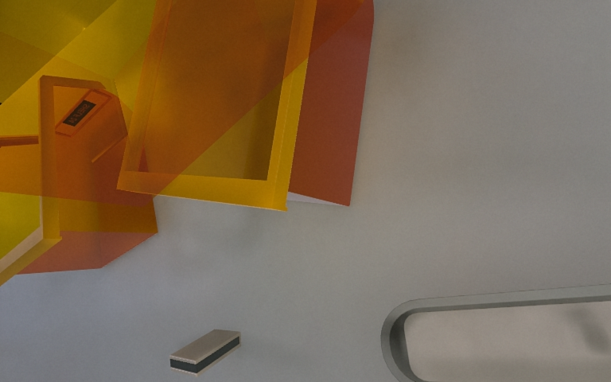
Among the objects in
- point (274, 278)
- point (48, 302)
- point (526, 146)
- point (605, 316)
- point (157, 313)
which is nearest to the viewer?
point (605, 316)

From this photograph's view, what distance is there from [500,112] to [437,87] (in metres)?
0.05

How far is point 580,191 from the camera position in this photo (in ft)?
0.65

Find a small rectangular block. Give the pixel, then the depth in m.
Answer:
[215,340], 0.299 m

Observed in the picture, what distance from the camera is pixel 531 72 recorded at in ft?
0.73

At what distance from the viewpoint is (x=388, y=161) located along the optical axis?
26.4 cm

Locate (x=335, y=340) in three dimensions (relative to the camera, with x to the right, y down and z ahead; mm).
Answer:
(25, 126, 262)

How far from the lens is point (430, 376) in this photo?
0.22 metres

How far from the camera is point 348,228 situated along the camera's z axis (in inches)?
10.73

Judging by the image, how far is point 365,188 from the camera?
27.1cm

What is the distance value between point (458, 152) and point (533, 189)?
55mm

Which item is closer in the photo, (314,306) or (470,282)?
(470,282)

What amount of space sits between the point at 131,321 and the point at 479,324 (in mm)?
398

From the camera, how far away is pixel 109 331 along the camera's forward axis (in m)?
0.42

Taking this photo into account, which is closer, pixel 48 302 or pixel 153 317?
pixel 153 317

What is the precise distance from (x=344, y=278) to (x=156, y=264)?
0.844 feet

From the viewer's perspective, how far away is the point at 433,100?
254 mm

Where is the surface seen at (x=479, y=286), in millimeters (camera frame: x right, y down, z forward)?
(122, 67, 217)
